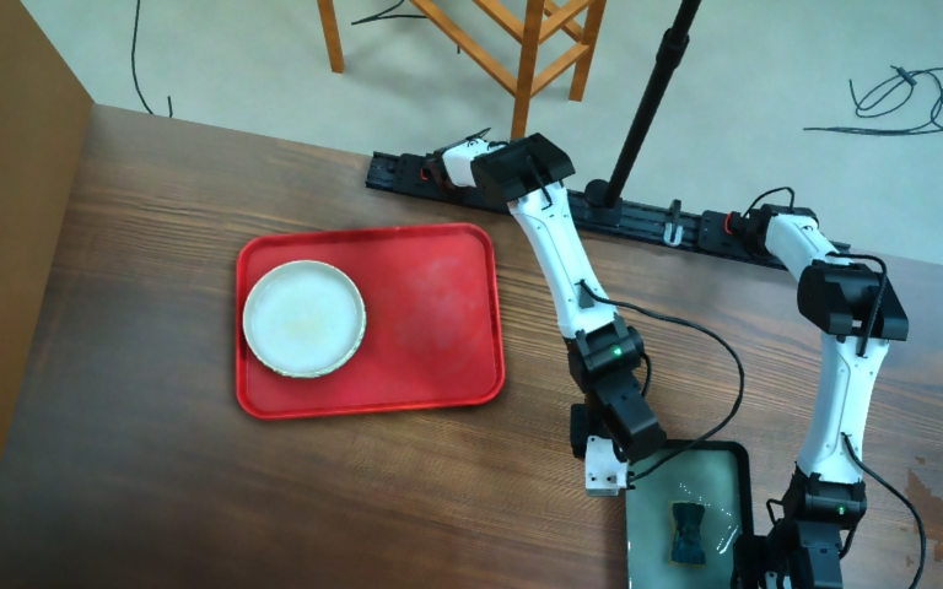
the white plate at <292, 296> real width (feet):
0.6
